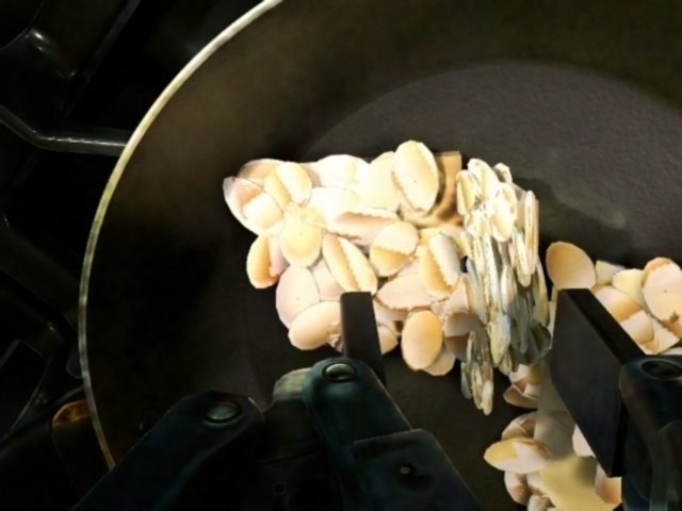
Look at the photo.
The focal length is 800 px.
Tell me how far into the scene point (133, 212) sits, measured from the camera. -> 7.3 in, roughly.
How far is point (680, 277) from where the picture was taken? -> 7.6 in from the camera.
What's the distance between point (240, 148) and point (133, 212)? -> My estimate is 1.2 in.
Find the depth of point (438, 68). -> It's 7.5 in away.
